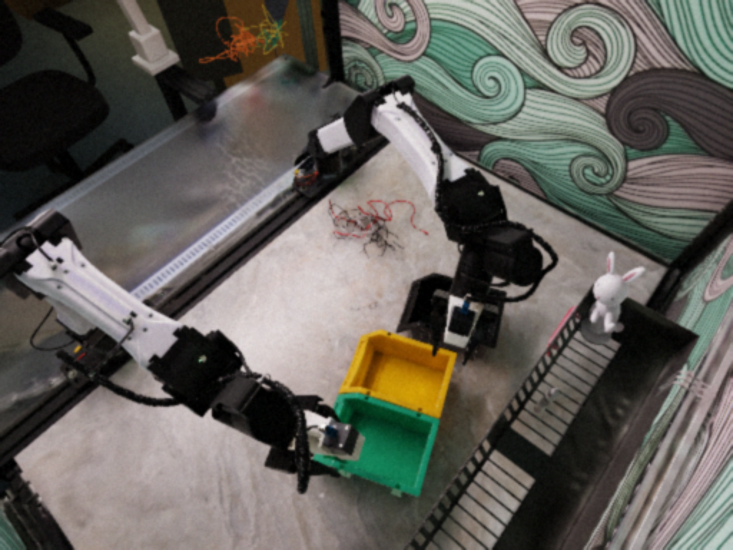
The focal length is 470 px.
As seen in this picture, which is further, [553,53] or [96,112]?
[96,112]

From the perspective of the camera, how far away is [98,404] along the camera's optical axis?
85.6cm

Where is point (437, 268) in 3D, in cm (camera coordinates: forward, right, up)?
(99.5, 15.2, 1.4)

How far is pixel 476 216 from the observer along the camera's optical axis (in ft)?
2.153

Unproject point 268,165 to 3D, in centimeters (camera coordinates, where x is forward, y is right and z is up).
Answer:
(118.0, -24.9, 27.8)

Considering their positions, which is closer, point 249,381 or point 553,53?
point 249,381

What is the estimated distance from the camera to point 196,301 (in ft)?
3.173

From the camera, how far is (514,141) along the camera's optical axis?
3.641 feet

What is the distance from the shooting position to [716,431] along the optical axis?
409 millimetres

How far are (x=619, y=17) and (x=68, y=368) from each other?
117.6 centimetres

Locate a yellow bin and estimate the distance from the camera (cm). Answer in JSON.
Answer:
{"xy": [392, 377], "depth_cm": 86.2}

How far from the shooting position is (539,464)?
0.475m

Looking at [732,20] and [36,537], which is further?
[36,537]

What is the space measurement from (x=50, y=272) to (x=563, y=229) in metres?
0.954

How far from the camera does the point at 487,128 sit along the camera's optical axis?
114.0cm

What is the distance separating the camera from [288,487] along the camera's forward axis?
30.25 inches

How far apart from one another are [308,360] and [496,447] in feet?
1.552

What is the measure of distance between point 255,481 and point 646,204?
3.099ft
